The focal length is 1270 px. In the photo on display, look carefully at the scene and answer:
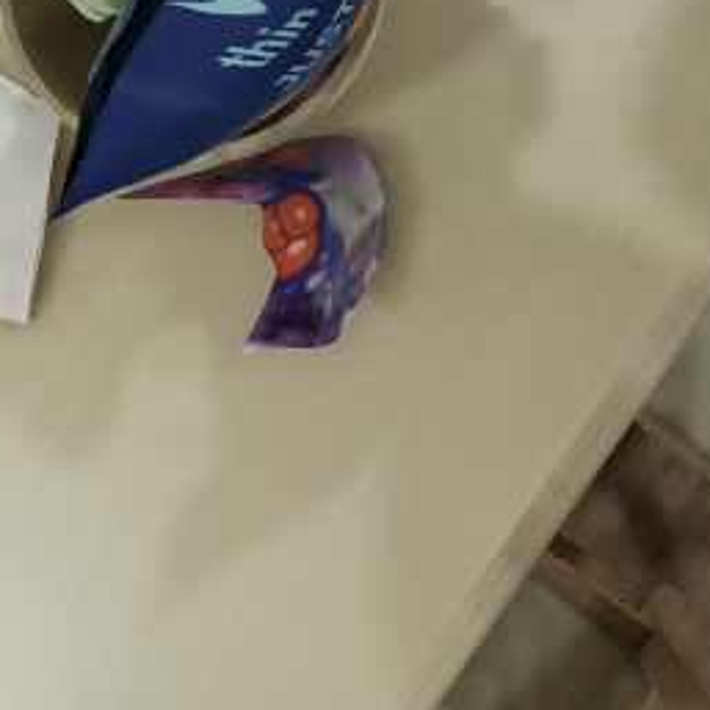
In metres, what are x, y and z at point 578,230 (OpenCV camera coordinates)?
(0.167, -0.093, 0.946)

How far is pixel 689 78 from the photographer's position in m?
0.93

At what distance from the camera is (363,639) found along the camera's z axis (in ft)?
3.19

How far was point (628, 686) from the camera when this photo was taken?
1270mm

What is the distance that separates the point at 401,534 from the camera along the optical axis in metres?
0.97

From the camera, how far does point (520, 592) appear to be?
4.210 ft

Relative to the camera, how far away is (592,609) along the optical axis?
1285 millimetres

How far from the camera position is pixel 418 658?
0.96 metres

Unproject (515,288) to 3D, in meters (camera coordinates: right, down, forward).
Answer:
(0.119, -0.051, 0.953)

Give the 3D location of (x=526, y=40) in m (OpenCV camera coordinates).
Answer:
(0.131, -0.240, 0.950)

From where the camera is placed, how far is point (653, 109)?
0.94m

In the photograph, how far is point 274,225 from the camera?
879 mm
